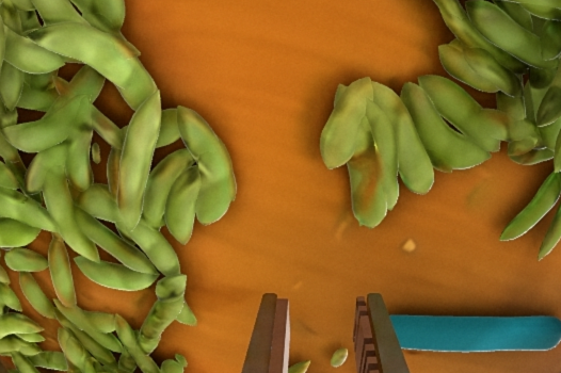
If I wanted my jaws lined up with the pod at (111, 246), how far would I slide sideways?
Left by 87 mm
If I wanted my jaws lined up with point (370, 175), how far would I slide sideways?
Right by 18 mm
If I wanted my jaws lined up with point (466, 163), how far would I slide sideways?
Right by 55 mm
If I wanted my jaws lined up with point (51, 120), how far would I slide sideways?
Left by 100 mm
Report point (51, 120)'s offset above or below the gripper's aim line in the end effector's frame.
Up by 56 mm
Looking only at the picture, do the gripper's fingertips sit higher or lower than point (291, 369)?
Higher
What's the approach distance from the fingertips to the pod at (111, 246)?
37 mm
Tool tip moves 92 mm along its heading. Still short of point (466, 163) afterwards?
No
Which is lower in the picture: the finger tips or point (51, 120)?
The finger tips
